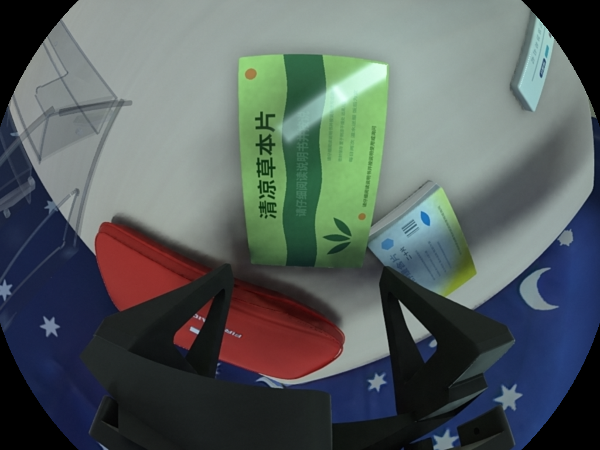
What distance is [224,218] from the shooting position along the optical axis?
0.149 m

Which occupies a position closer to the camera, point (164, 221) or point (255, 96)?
point (255, 96)

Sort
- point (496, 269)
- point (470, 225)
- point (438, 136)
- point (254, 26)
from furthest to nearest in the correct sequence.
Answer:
point (496, 269) → point (470, 225) → point (438, 136) → point (254, 26)

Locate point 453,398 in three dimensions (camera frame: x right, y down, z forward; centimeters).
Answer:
(4.9, 5.5, 4.1)

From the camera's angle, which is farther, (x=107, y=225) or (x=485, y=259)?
(x=485, y=259)

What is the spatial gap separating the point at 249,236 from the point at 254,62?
0.321 feet

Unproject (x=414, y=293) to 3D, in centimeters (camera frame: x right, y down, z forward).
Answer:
(4.6, 2.7, 7.6)

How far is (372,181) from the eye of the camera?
111 mm

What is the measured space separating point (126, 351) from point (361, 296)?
178 mm

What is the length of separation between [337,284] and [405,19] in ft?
0.661

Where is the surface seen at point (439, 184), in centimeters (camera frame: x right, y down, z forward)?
(9.8, -2.8, 12.9)

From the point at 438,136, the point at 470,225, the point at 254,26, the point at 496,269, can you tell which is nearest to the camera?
the point at 254,26

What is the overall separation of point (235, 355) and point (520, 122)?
338 millimetres

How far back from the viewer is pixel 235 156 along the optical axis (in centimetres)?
12.7

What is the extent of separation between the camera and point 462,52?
0.082 m

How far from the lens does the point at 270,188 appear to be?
0.115m

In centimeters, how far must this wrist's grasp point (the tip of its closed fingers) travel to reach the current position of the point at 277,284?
6.8

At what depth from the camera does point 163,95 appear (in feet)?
0.347

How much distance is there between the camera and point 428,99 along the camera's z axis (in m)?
0.103

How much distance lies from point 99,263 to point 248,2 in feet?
0.797

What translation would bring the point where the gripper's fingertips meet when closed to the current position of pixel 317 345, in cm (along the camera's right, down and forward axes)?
(1.1, 7.9, 5.4)

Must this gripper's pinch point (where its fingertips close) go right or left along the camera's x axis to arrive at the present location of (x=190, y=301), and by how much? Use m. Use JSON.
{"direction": "left", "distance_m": 0.045}

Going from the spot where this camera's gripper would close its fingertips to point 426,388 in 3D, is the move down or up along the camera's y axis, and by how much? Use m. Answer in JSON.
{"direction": "down", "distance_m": 0.033}

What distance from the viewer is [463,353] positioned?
0.042 m

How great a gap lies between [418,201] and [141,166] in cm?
19.7

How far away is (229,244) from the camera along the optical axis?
0.522ft
